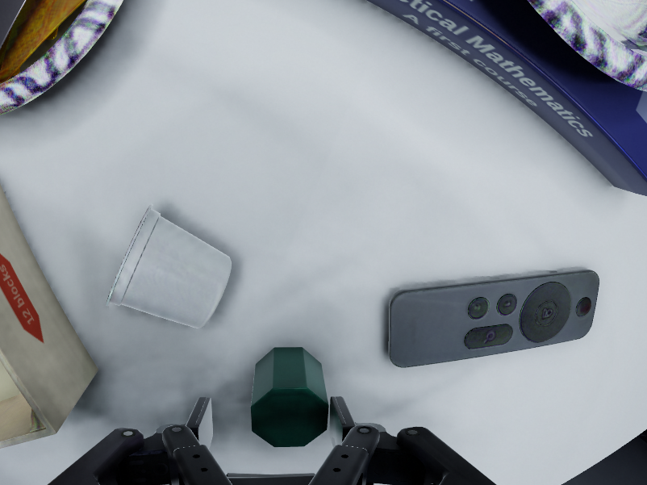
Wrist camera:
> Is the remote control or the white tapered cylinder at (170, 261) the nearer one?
the white tapered cylinder
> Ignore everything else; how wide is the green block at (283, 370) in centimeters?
approx. 4 cm
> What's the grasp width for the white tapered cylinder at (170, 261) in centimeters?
approx. 4 cm
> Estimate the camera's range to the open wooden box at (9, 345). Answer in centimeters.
approx. 17 cm
